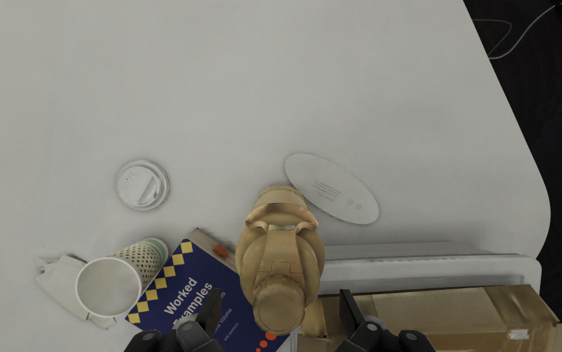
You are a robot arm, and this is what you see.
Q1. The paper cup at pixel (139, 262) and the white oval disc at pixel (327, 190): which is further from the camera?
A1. It would be the white oval disc.

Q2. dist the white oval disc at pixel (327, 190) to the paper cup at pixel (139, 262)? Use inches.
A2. Looks like 12.3 inches.

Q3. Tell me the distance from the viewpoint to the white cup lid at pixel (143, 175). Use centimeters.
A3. About 41.1 centimeters.

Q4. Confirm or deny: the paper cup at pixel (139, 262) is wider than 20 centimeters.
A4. No

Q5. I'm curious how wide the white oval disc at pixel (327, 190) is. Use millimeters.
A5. Best guess: 80 millimeters.

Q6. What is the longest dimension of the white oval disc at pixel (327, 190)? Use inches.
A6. About 7.6 inches, I think.

